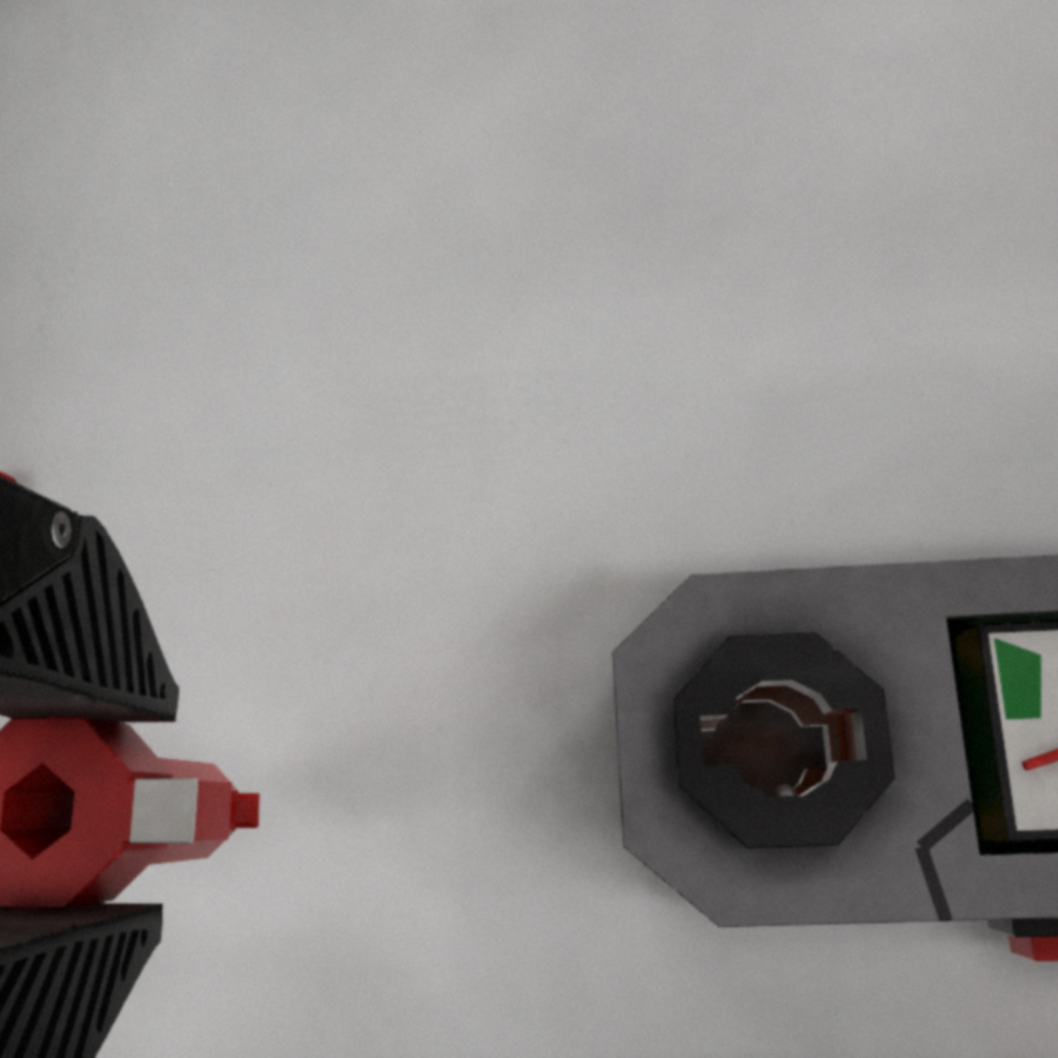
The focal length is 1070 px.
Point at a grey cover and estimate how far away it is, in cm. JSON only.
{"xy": [784, 631], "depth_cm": 22.7}
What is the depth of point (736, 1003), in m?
0.250
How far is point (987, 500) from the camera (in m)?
0.275
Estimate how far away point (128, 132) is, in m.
0.330
